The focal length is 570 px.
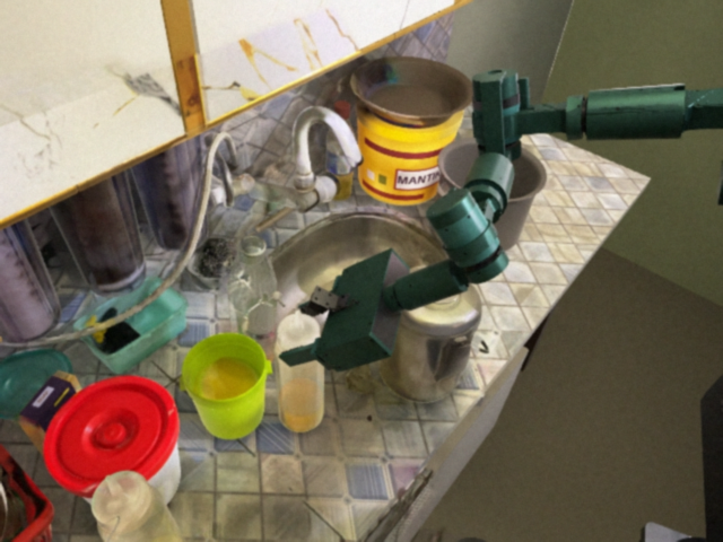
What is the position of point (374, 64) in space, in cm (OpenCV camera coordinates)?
(2.9, -46.7, 128.2)

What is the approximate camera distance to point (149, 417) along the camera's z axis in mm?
749

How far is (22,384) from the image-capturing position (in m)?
0.854

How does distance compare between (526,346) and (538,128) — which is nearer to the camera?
(538,128)

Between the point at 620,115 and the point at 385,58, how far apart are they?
27.80 inches

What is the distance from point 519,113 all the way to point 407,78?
592 millimetres

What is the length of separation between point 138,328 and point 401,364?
494 millimetres

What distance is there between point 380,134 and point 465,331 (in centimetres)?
53.9

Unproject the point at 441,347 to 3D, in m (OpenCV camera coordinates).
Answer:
(0.119, 0.114, 0.842)

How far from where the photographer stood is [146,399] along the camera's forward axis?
767 millimetres

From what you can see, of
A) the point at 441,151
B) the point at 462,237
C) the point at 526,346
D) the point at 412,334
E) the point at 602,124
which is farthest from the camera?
the point at 526,346

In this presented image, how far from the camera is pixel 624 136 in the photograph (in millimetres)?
737

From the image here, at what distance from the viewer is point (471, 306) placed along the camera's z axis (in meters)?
0.857

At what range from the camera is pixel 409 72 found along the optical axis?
1313mm

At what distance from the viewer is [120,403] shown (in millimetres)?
760

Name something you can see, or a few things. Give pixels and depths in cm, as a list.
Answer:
- thin curved strip (61,339): 89.4 cm
- round metal pan (440,86): 129.8 cm
- lime green container (234,358): 90.8 cm

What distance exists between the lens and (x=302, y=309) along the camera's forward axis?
0.829m

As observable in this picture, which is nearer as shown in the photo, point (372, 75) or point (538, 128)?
point (538, 128)
